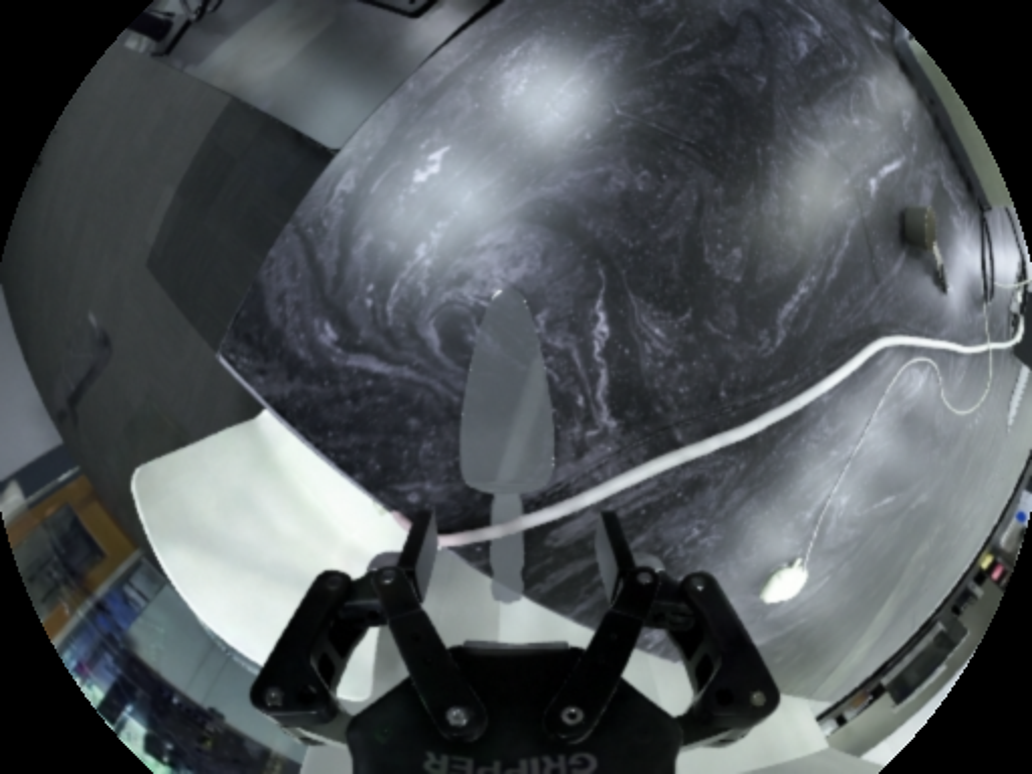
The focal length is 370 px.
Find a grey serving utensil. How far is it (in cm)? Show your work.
Pixel: (500, 428)
Edge pixels: (463, 407), (550, 407)
Span in the image = 550 - 463 = 87 px
True span: about 5.0 cm
Distance from the camera = focal length * true span / span in the image = 370 * 5.0 / 87 = 21.3 cm
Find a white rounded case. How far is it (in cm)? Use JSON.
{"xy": [785, 583], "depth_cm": 25.3}
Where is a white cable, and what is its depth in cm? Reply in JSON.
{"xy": [641, 470], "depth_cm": 19.3}
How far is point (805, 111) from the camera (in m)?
0.154
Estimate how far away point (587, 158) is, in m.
0.176
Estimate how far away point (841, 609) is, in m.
0.323
